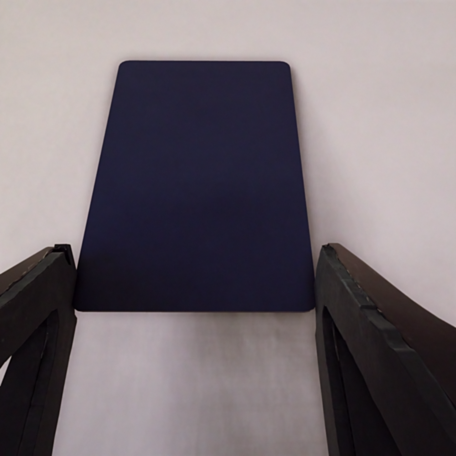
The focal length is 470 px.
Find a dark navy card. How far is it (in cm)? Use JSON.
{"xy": [193, 185], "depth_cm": 12.0}
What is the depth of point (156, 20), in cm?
15.5
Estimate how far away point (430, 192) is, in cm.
14.3
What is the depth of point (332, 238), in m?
0.14
